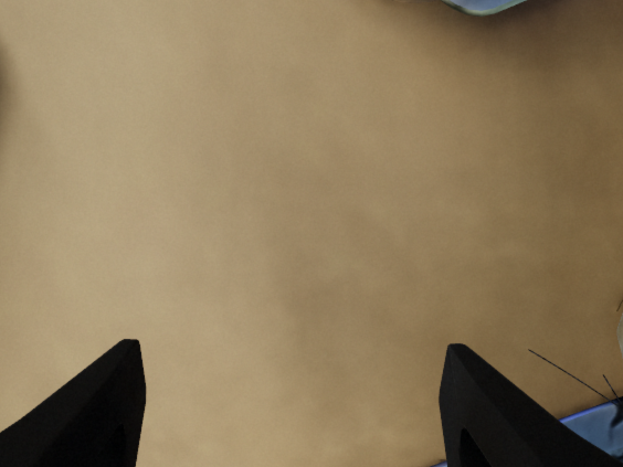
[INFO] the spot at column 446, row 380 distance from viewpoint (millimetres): 114
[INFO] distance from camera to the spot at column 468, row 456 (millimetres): 104
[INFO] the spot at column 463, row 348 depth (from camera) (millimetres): 110
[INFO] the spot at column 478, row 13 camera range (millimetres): 157
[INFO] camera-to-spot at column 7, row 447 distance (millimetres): 74
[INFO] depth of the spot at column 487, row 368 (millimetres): 101
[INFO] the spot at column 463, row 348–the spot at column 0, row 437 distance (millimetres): 72
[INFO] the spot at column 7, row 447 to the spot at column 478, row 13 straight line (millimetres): 139
